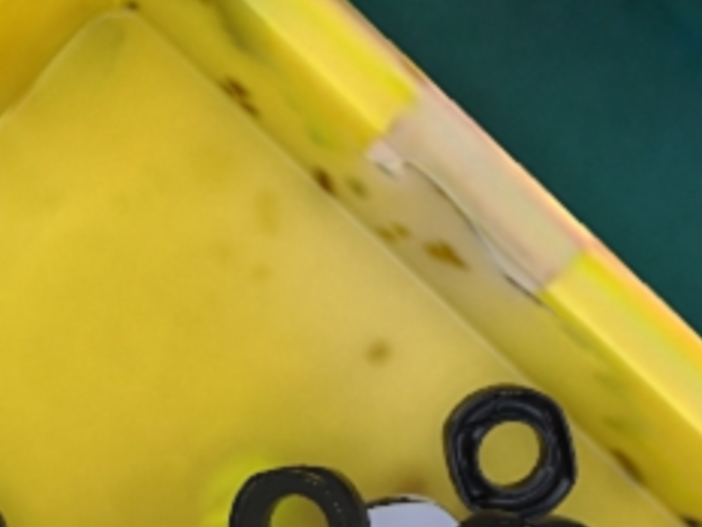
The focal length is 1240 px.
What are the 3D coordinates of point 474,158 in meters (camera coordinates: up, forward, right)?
(0.019, 0.225, 0.021)

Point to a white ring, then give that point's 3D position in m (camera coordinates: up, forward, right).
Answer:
(405, 522), at (-0.050, 0.244, 0.010)

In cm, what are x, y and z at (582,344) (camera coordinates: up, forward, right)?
(-1.5, 23.6, 4.2)

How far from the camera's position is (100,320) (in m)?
0.24

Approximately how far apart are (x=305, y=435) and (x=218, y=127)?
64mm

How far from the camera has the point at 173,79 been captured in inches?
9.57

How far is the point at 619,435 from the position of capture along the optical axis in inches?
9.95

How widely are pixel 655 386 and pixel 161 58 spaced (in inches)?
4.38

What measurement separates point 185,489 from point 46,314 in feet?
0.15

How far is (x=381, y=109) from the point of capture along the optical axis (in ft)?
0.73

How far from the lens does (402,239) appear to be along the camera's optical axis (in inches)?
9.69

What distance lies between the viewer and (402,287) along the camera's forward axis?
25.2 cm

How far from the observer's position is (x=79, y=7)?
0.23 m

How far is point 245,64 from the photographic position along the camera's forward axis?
233 mm
